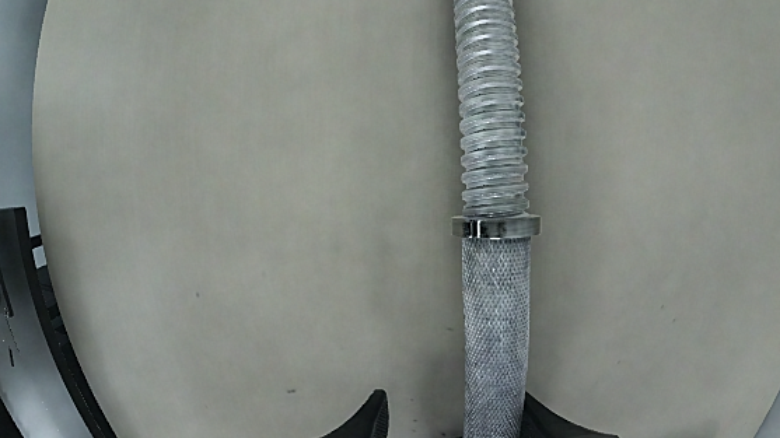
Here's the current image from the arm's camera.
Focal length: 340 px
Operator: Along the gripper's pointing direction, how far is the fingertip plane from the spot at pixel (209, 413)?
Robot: 2.1 cm.
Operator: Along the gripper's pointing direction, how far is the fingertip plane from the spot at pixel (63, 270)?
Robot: 0.6 cm.
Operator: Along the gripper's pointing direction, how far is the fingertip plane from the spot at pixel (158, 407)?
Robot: 2.1 cm.
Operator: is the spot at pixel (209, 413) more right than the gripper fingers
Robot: No.
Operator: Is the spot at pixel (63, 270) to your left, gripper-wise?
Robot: Yes.
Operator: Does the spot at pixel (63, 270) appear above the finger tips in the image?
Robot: Yes.
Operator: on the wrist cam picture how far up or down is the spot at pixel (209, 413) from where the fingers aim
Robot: 4.1 cm down.
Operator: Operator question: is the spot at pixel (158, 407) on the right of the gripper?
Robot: No.
